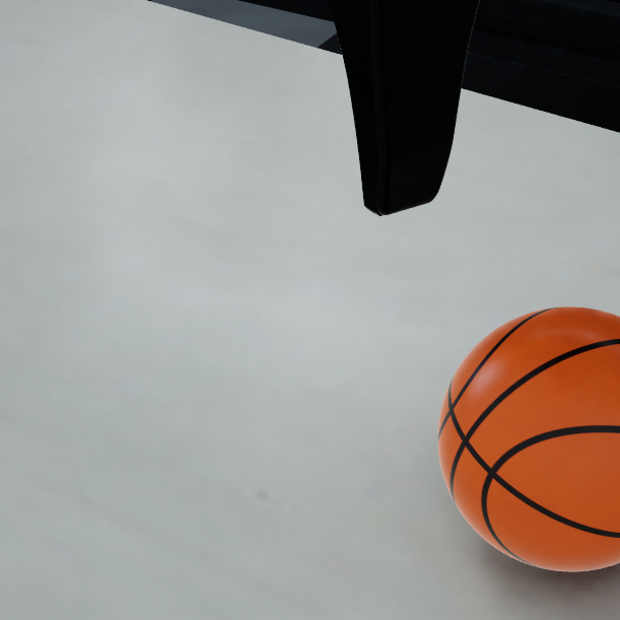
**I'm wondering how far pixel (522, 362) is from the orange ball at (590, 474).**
The distance is about 29 millimetres.

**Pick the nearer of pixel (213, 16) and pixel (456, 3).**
Pixel (456, 3), I think.

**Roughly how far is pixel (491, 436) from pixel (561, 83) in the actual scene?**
I'd say 701 millimetres.

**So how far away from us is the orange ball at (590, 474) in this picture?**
408 millimetres, roughly.

